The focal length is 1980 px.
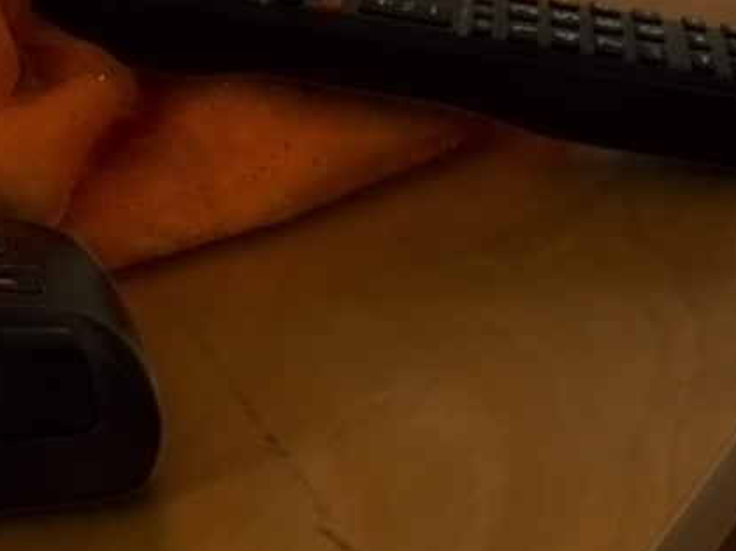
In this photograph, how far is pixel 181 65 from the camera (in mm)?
483

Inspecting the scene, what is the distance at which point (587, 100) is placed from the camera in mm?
478

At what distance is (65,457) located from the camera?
1.137ft

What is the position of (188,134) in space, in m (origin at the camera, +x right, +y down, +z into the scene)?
(-0.043, -0.034, 0.473)

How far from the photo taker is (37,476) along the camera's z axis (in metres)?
0.346

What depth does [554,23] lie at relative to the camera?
1.608 ft

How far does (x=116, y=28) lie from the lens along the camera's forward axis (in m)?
0.479

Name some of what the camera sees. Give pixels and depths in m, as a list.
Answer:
- black remote (608,100): 0.477 m

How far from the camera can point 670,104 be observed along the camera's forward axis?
477mm

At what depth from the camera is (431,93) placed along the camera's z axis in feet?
1.578

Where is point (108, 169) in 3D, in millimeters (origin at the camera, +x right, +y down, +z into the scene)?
(-62, -25, 470)

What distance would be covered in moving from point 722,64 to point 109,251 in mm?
157
